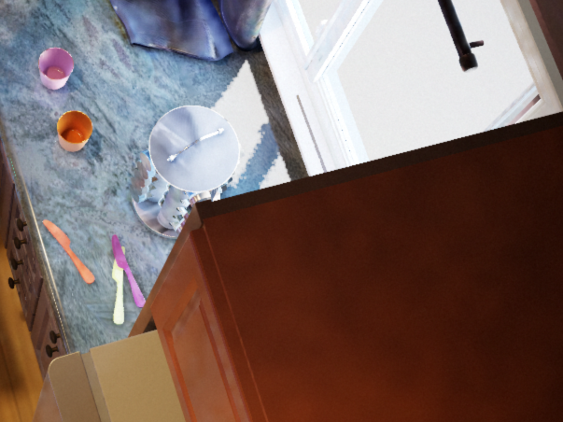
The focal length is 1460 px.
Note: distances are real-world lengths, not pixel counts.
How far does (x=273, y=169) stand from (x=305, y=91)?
0.190 metres

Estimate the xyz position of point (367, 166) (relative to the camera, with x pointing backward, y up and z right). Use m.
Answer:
(-1.923, 0.058, 0.113)

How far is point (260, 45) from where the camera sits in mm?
3388

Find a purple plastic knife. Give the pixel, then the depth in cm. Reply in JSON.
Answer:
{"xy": [118, 250], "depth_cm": 316.0}

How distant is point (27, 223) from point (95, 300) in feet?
0.737

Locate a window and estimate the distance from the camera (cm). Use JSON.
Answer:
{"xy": [339, 23], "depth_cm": 301.0}

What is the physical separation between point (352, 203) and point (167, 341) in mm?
423

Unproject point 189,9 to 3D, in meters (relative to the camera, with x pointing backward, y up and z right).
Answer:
(-3.316, 0.457, -0.210)

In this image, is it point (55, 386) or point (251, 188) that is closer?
point (55, 386)

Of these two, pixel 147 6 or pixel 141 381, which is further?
pixel 147 6

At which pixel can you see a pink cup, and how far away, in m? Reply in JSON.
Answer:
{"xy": [62, 65], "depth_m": 3.246}

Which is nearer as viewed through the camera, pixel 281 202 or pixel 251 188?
pixel 281 202

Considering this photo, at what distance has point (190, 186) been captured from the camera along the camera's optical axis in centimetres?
289.1

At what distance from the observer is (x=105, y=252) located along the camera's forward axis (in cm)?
316.0

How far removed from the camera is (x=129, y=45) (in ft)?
10.885

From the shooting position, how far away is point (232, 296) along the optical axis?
1.830 meters

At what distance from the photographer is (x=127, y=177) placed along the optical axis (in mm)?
3222

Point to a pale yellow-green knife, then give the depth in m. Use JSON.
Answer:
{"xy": [119, 302], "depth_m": 3.126}

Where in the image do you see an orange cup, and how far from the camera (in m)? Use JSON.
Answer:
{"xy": [74, 136], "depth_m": 3.222}

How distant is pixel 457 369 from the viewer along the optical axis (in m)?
1.864

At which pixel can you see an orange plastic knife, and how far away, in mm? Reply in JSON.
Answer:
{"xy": [61, 235], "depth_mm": 3148}

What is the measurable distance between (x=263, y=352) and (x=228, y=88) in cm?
159.1

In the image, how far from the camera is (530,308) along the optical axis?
6.270ft
